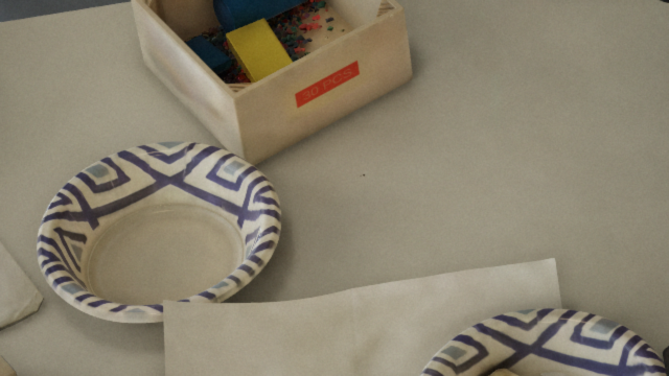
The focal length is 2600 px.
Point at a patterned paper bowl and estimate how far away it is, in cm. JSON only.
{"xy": [96, 237], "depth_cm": 163.4}
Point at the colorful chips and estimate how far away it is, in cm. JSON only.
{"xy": [293, 50], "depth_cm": 173.1}
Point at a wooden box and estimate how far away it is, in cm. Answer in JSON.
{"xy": [343, 70], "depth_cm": 167.0}
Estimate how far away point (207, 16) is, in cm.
175.6
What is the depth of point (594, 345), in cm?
149.7
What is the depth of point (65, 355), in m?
1.574
